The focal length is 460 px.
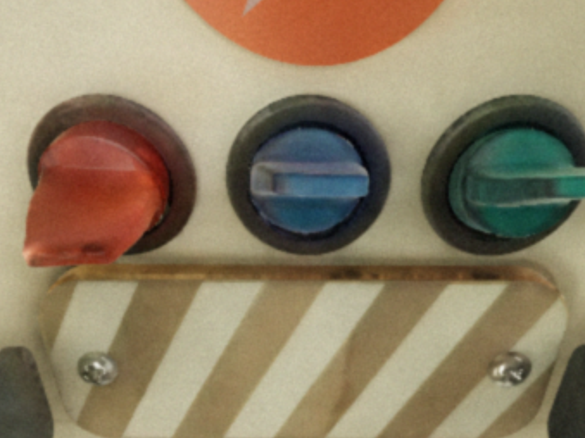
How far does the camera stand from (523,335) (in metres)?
0.071

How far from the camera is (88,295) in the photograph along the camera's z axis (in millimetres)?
68

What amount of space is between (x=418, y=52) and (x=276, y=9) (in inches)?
0.73

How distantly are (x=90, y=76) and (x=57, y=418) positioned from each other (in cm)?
6.2

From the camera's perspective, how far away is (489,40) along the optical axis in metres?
0.060

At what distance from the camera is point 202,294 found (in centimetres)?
6.8

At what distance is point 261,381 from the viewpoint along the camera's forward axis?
0.074 meters

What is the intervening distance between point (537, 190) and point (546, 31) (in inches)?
0.96

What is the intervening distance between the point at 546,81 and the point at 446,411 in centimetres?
5.4

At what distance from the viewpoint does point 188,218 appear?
0.068 m

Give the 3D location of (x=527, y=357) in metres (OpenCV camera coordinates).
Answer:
(0.038, 0.023, 0.072)

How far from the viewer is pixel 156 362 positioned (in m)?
0.072

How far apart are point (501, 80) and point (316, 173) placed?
0.103ft

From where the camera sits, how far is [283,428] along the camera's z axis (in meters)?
0.078

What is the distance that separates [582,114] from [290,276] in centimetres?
4.6

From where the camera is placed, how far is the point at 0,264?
7.1 centimetres

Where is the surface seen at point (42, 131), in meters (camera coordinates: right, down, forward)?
(-0.033, -0.011, 0.062)

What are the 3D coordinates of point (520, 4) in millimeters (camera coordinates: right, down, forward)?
(28, -26, 59)
